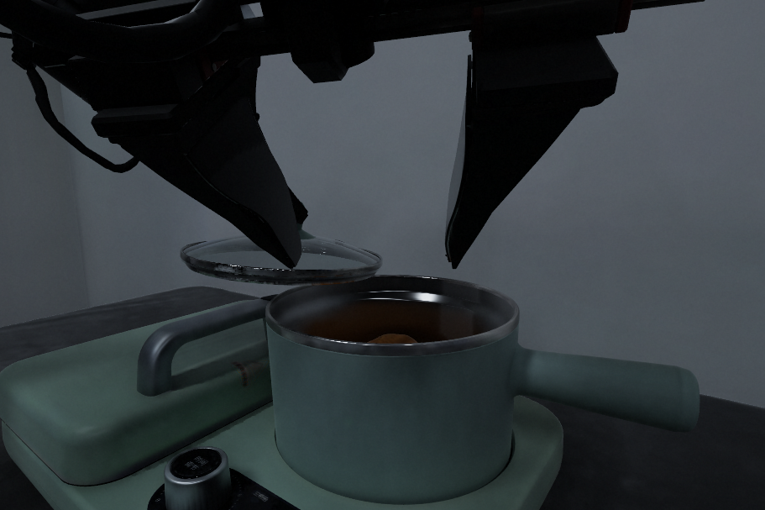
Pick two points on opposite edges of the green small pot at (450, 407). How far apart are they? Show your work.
Actual span: about 20.9 cm
Edges: (273, 400), (673, 365)
Span in pixels = sqrt((673 - 273)^2 + (400 - 365)^2) = 402 px
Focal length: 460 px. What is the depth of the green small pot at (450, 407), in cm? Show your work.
Distance from the camera = focal length * actual span / span in pixels = 460 * 20.9 / 402 = 23.9 cm
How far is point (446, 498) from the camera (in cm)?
23.7
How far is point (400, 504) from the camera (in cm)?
23.3
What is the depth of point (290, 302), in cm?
33.3
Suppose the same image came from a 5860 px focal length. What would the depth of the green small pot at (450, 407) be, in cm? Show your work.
Distance from the camera = focal length * actual span / span in pixels = 5860 * 20.9 / 402 = 304.7 cm
